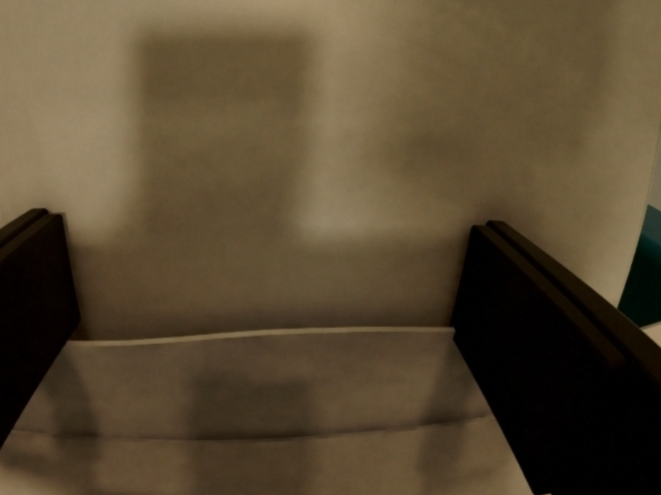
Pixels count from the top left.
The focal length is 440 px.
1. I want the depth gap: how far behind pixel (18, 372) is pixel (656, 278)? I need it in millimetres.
295 mm behind.
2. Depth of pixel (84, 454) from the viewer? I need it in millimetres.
Depth: 84 mm.
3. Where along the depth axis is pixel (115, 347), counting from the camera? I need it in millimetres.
Maybe 71 mm.
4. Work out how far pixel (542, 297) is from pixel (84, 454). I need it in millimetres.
roughly 99 mm
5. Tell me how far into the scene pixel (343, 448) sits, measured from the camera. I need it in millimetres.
90 mm or so.
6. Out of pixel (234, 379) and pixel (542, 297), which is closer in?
The nearer one is pixel (542, 297).
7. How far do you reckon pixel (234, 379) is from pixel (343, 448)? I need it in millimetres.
That's roughly 29 mm.
